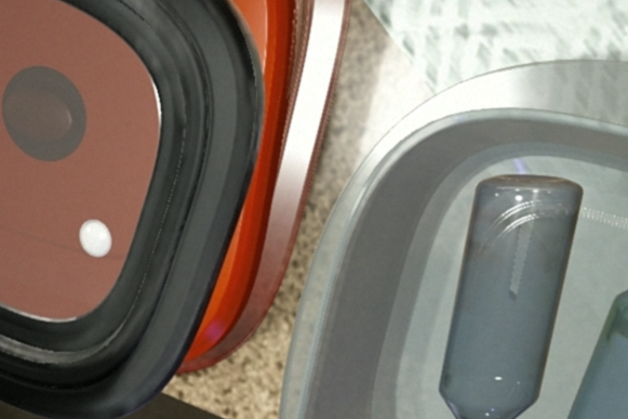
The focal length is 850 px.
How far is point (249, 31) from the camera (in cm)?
24.9
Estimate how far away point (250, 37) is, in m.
0.249
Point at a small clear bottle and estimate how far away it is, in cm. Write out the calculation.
Location: (506, 246)
Edges: (449, 324), (550, 346)
Size in the image = √((550 - 449)² + (346 - 324)²) = 103 px
Physical size ≈ 3.3 cm
Depth = focal length · physical size / size in the image = 850 · 3.3 / 103 = 27.2 cm
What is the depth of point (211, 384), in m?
0.343
